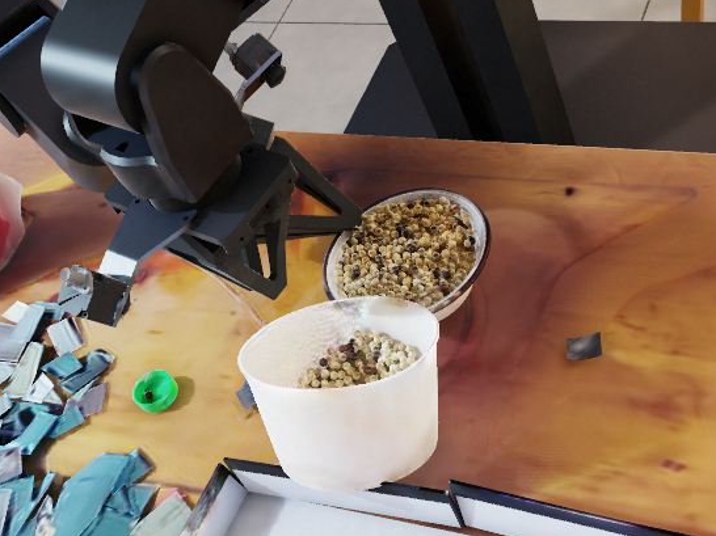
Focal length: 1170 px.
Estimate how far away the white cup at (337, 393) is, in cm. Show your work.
True span ~ 10.7 cm
Endpoints: (253, 393), (437, 393)
Span in the image = 437 - 253 = 184 px
Distance from the camera = focal length * true span / span in the image = 1170 * 10.7 / 184 = 68.0 cm
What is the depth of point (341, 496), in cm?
71.9
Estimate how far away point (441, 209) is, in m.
0.798
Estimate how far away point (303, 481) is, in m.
0.696
